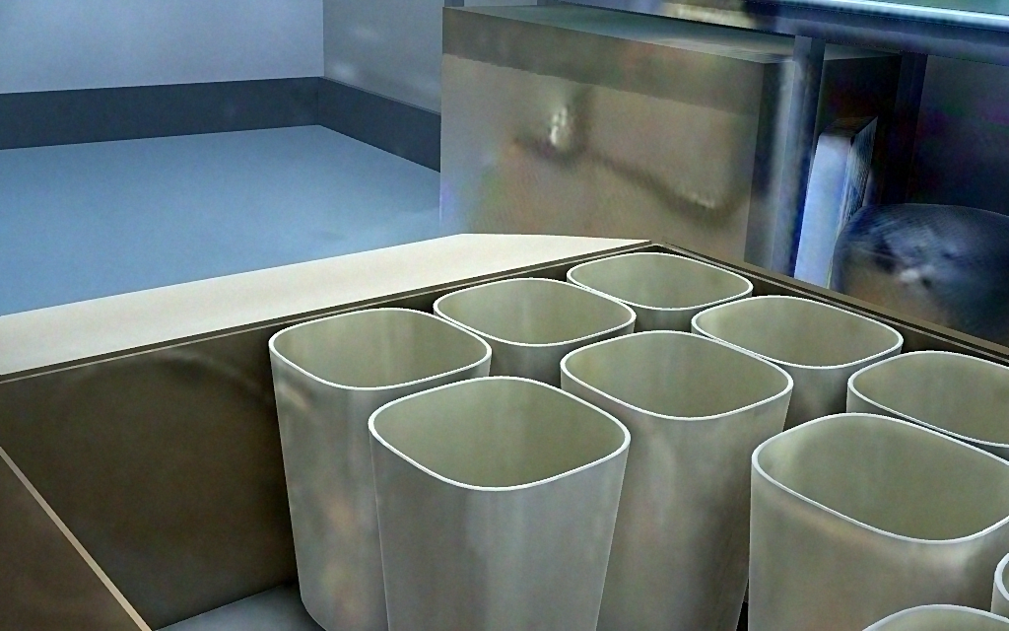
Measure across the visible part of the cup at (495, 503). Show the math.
Physical span ≈ 11.1 cm
Endpoints: (376, 503), (618, 503)
Span in pixels = 618 - 376 = 242 px
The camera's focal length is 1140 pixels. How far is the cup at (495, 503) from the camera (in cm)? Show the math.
Distance from the camera = focal length × physical span / span in pixels = 1140 × 11.1 / 242 = 52.3 cm
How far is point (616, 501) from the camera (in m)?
0.523
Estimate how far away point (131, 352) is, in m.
0.592
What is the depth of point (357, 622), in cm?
62.5
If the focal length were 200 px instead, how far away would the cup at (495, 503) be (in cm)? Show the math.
Distance from the camera = focal length × physical span / span in pixels = 200 × 11.1 / 242 = 9.2 cm
